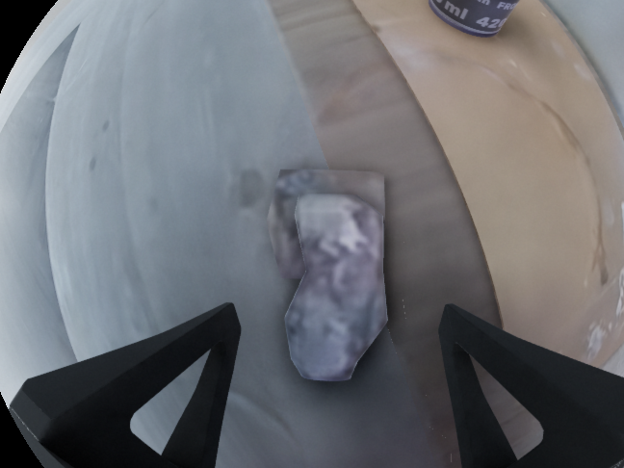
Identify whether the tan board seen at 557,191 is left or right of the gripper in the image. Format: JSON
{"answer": "right"}
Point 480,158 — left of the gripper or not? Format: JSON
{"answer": false}
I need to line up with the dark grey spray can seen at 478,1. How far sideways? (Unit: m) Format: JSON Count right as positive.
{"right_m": 0.090}
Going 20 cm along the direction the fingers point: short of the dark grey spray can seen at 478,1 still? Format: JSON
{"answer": false}
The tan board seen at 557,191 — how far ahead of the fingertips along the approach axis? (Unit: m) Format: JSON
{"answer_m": 0.069}
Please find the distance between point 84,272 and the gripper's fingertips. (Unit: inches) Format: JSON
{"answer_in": 9.0}
